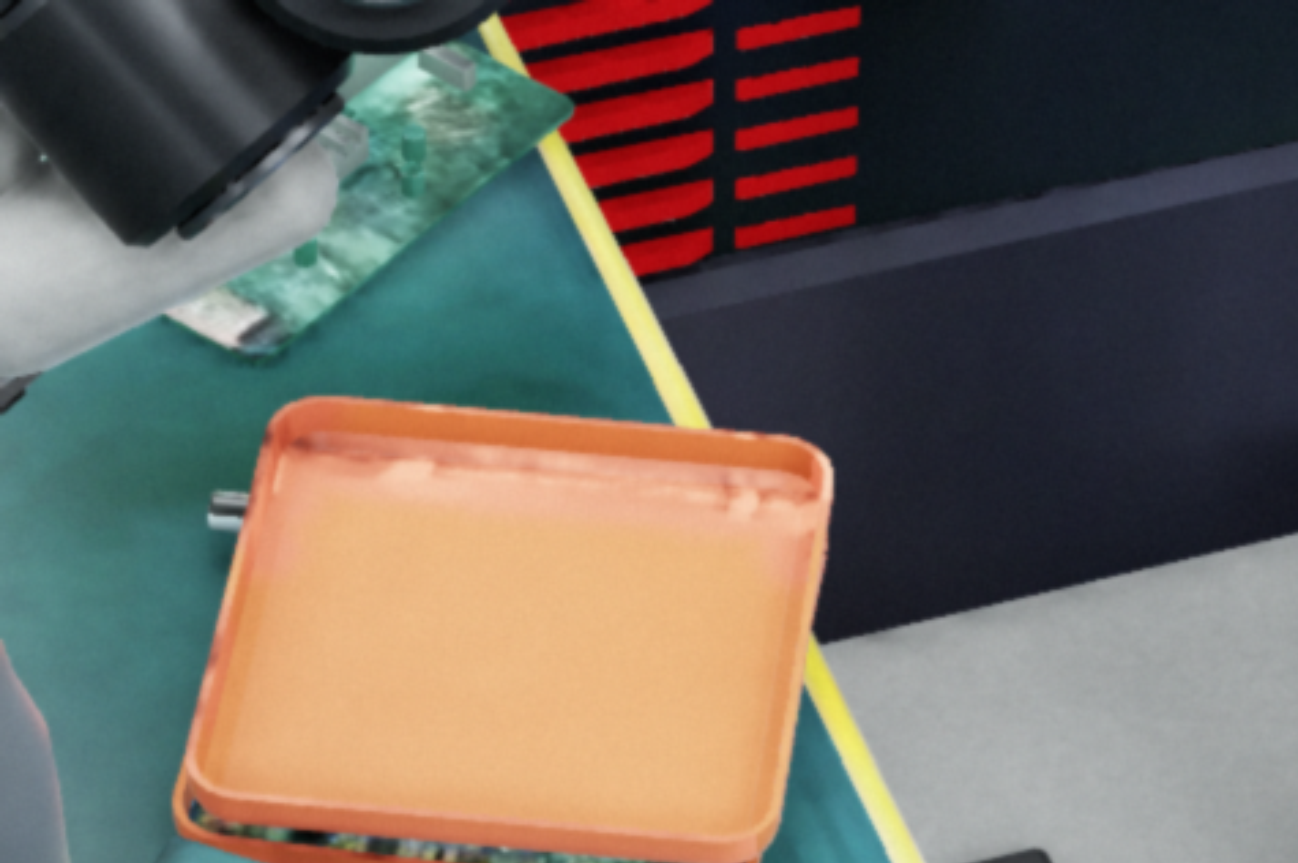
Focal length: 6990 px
Comparing the orange cover seen at (591, 599) with the red slats seen at (668, 53), the object at greater depth is the red slats.
